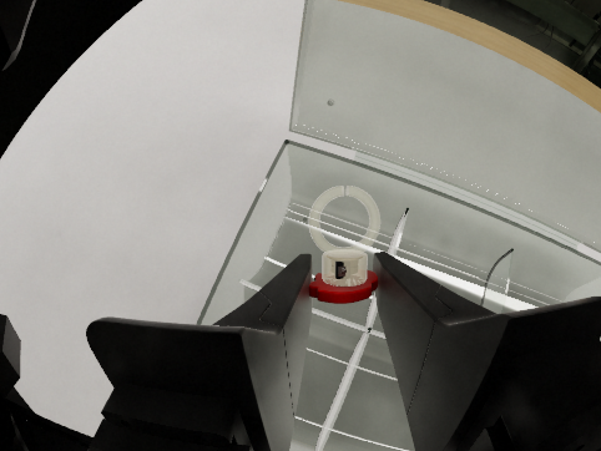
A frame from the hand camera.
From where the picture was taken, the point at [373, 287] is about 0.097m away.
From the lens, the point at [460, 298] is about 0.067m away.
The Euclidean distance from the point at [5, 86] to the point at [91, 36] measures 0.421m.
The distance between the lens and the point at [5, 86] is 0.654m.
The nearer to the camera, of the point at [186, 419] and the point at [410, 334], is the point at [186, 419].
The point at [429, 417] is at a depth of 0.059m.
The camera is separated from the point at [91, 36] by 0.912m.
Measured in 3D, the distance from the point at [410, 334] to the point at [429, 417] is 0.022m.
